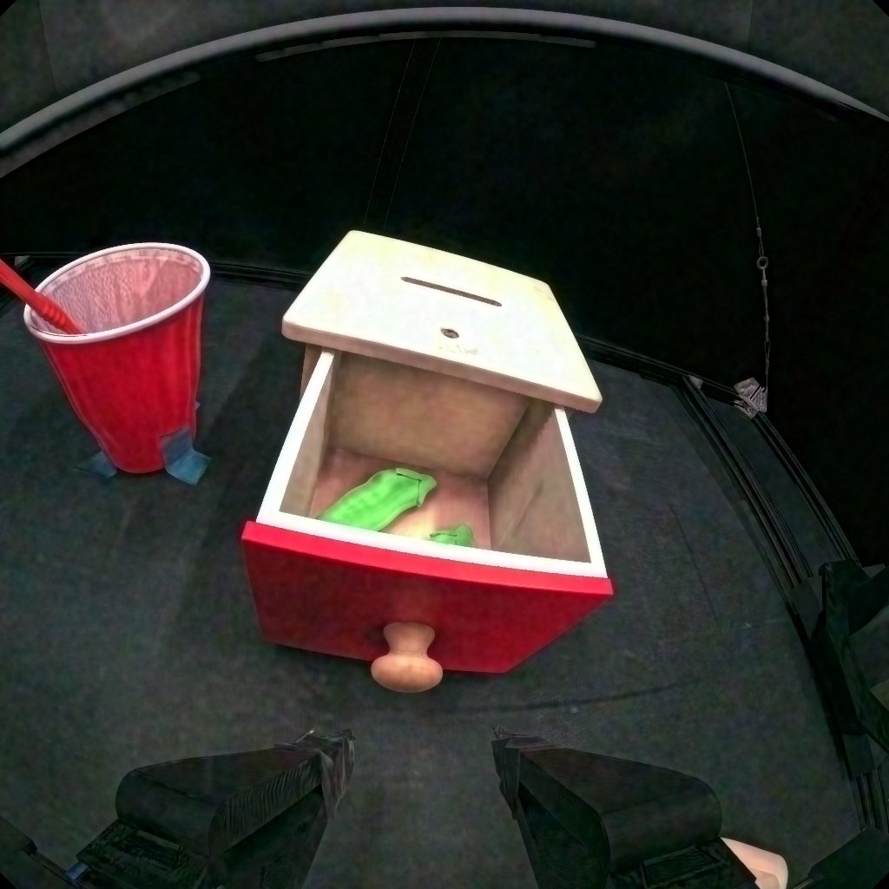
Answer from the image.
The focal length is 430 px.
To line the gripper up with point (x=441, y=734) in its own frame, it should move 0.2 inches to the right and 1.3 inches down.
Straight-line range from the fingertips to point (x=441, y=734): 2.6 inches.
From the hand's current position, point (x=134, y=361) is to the left.
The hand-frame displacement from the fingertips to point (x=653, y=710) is 5.0 inches to the right, 2.1 inches down and 3.4 inches forward.
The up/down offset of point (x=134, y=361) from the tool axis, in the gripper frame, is 5.2 inches up.
